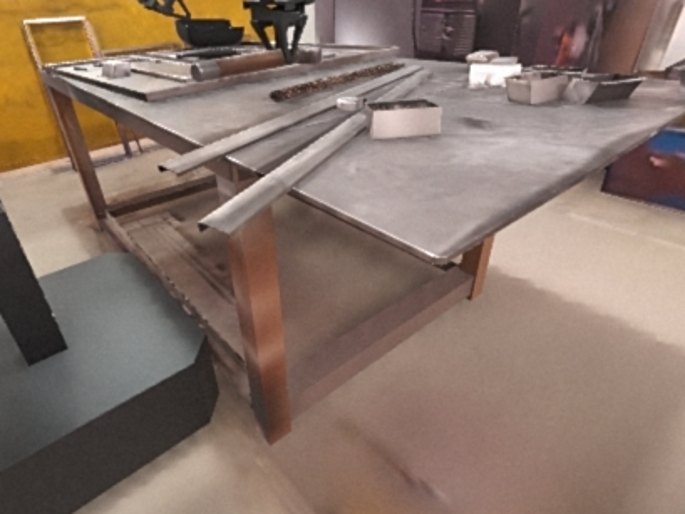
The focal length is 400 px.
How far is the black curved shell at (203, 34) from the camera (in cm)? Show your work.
Actual size ≈ 28.4 cm
Edges: (177, 34), (244, 34)
Apparent size = 244 - 177 = 67 px
Distance from the camera = focal length * actual size / apparent size = 400 * 28.4 / 67 = 169.6 cm
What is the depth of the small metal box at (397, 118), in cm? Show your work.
Actual size ≈ 10.5 cm
Edges: (366, 121), (440, 116)
Apparent size = sqrt((440 - 366)^2 + (121 - 116)^2) = 74 px
Distance from the camera = focal length * actual size / apparent size = 400 * 10.5 / 74 = 56.8 cm
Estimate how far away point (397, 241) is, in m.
0.349
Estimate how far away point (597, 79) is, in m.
0.732
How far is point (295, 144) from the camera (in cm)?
58.6
